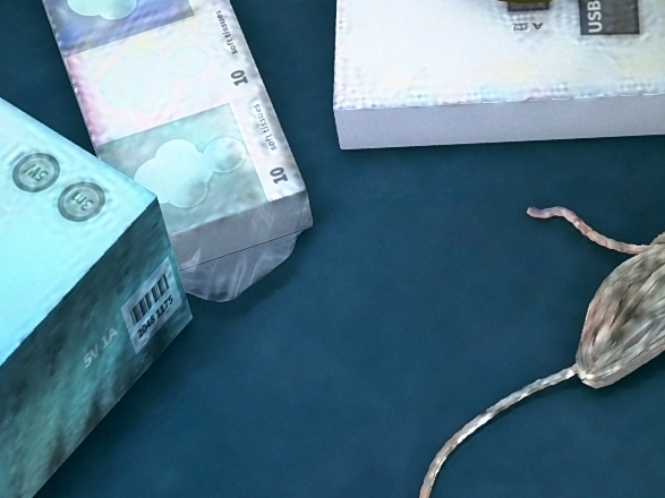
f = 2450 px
depth reading for the short beige cord located at column 574, row 219 (centimetres)	103.7
3D distance between the surface at column 510, row 116 and the long thin cord located at column 427, row 482 (centimetres)	17.2
the long thin cord located at column 427, row 482 depth value (centimetres)	98.0
measured distance the short beige cord located at column 574, row 219 to the surface at column 349, row 431 (centimetres)	13.5
depth of the surface at column 426, row 190 (centimetres)	106.0
range to the surface at column 349, row 431 (centimetres)	100.0
